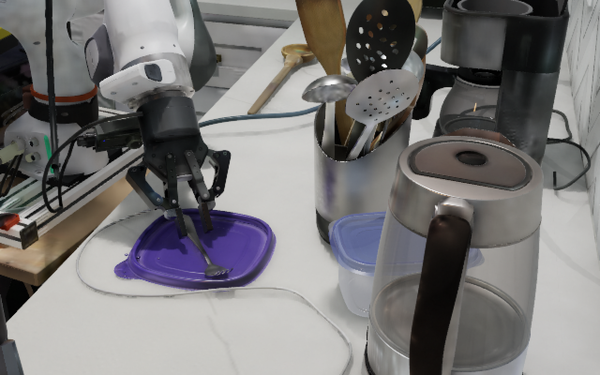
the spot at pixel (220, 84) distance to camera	2142 millimetres
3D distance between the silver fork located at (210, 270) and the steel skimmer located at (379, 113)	280 millimetres
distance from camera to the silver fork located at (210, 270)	917 millimetres
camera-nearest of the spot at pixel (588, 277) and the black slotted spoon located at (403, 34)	The black slotted spoon located at (403, 34)
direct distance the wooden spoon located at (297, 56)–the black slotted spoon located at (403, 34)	833 millimetres
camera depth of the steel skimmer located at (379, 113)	815 millimetres
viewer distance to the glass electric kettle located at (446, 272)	580 millimetres
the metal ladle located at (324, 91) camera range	850 millimetres
